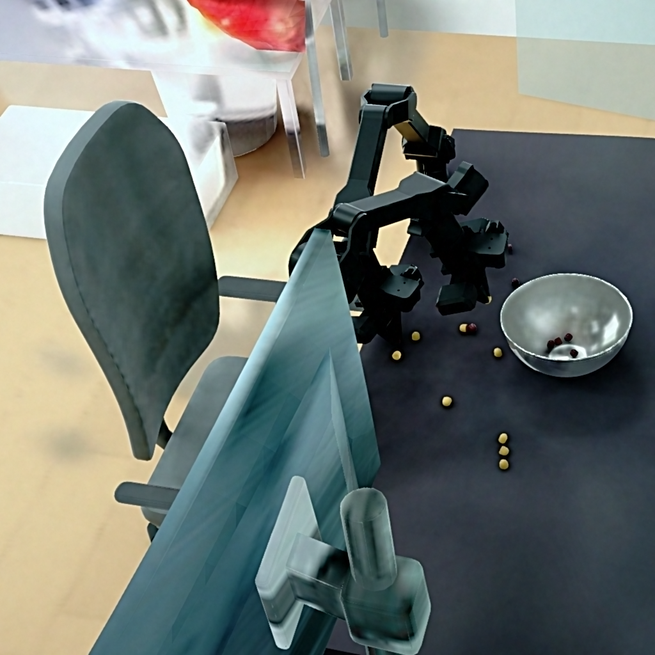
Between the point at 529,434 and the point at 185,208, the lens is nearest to the point at 529,434.
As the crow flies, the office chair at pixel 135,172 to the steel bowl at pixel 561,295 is 0.8 m.
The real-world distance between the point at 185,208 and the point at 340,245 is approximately 0.5 m.
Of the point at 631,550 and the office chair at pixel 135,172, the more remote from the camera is the office chair at pixel 135,172.
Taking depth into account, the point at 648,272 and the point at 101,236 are 1.0 m apart.
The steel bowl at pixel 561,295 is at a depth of 2.5 m.
